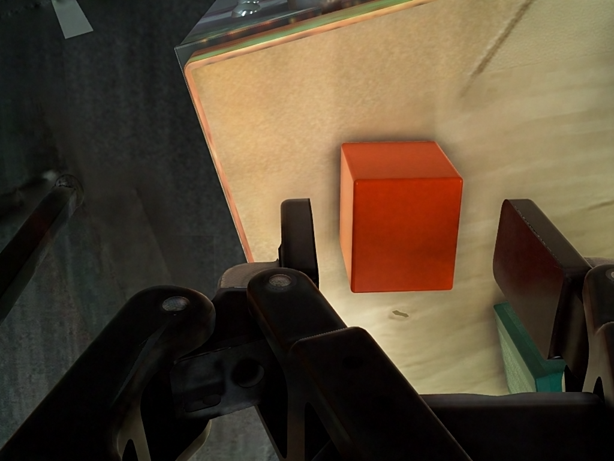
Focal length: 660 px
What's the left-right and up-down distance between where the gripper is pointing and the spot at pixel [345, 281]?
To line the gripper up with the spot at pixel [345, 281], it should move 1.0 cm to the left and 3.4 cm down.
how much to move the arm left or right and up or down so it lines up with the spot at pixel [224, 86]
The lateral and vertical move bringing the gripper in line with the spot at pixel [224, 86] is 4.5 cm to the left and 2.8 cm up.
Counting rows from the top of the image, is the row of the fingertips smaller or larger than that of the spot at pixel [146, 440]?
The row number is smaller for the fingertips.
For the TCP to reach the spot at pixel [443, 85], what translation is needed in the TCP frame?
Reaching the spot at pixel [443, 85] means the fingers travel 1.6 cm to the right, 2.8 cm up and 3.5 cm forward.
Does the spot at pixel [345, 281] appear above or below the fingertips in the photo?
In the photo, the spot at pixel [345, 281] is below the fingertips.
